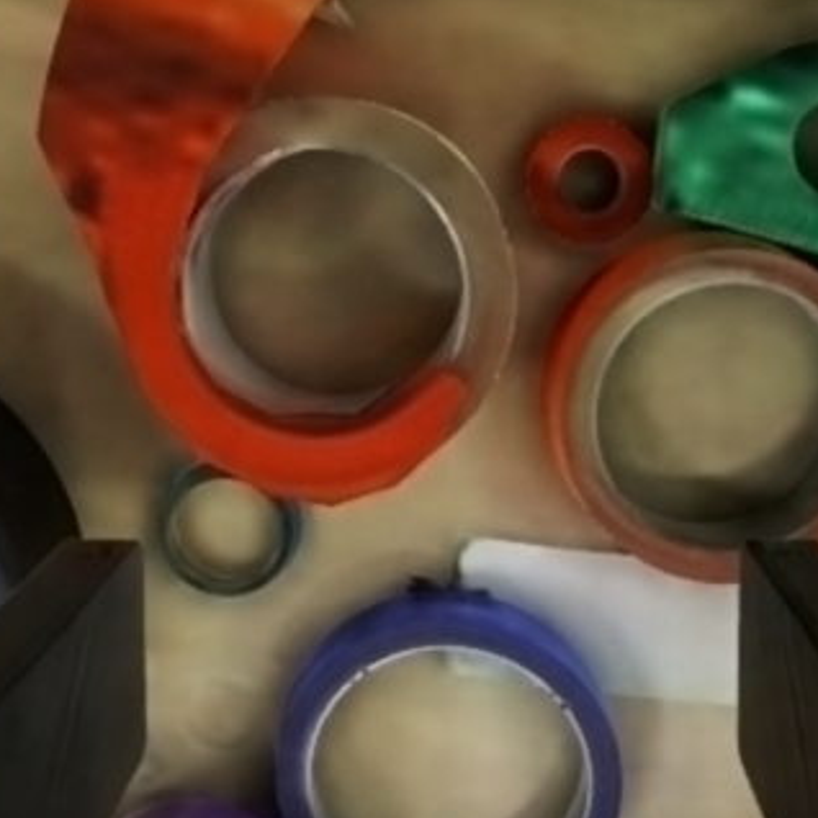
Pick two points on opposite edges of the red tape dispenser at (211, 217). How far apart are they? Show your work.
Actual span ~ 7.5 cm
Opposite edges: (108, 301), (356, 100)
Span in the image = sqrt((356 - 108)**2 + (301 - 100)**2) = 319 px
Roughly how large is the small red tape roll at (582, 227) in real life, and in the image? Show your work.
Actual span ~ 3.3 cm
Opposite edges: (590, 118), (590, 243)
Span in the image = 243 - 118 = 125 px
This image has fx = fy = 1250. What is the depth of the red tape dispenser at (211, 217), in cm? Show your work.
Distance from the camera = focal length * actual span / span in the image = 1250 * 7.5 / 319 = 29.4 cm
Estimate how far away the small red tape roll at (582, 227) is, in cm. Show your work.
Distance from the camera = focal length * actual span / span in the image = 1250 * 3.3 / 125 = 33.0 cm
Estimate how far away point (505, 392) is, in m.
0.349
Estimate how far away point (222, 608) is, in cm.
35.4
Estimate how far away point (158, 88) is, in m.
0.289
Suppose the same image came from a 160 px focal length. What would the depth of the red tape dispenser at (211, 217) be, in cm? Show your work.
Distance from the camera = focal length * actual span / span in the image = 160 * 7.5 / 319 = 3.8 cm
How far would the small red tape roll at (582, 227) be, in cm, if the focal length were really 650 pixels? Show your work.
Distance from the camera = focal length * actual span / span in the image = 650 * 3.3 / 125 = 17.2 cm
